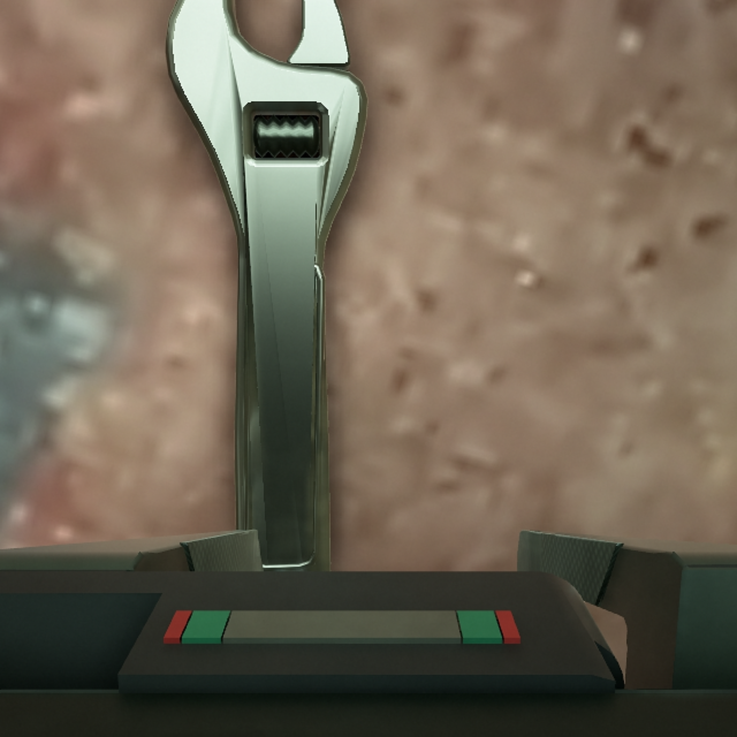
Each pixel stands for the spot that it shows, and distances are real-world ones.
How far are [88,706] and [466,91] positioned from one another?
5.85 inches

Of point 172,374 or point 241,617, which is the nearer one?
point 241,617

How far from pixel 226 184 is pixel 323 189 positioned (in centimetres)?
2.1

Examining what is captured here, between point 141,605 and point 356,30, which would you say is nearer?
point 141,605

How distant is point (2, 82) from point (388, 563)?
144 mm

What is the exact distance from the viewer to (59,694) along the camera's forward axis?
0.065 metres

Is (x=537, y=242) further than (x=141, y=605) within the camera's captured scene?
Yes

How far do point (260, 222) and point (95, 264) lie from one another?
0.135 feet

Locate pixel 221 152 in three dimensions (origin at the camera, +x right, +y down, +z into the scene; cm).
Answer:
(-3.1, -4.6, 16.1)

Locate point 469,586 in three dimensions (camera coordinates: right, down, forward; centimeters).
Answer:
(1.1, 2.3, 8.1)

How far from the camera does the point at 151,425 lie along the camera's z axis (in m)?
0.183

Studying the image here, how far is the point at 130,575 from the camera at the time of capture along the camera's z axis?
0.083 m

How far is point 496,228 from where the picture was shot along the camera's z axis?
0.179 m

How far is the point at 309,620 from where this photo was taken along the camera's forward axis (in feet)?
0.239

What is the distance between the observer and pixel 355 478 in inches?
7.49

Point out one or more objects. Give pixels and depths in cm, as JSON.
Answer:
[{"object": "adjustable wrench", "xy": [276, 355], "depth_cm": 17.2}]

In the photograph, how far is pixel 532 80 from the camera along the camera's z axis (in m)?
0.172

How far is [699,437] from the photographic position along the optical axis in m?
0.195
